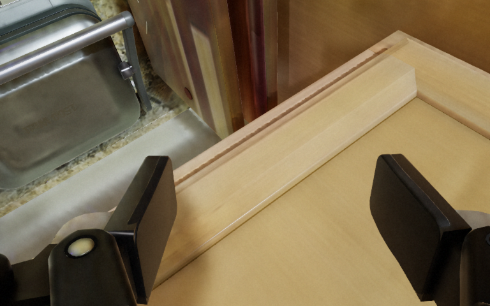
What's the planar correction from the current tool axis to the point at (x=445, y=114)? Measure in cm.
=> Right by 15.9 cm, down by 4.8 cm.
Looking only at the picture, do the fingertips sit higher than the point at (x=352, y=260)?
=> Yes.
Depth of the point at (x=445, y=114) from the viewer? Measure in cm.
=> About 30.0 cm.
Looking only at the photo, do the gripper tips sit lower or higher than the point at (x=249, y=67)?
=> Lower.
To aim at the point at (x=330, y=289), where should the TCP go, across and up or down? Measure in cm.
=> Right by 4.4 cm, down by 11.9 cm.
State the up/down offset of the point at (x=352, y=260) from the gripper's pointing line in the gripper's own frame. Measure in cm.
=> Down by 10.9 cm.
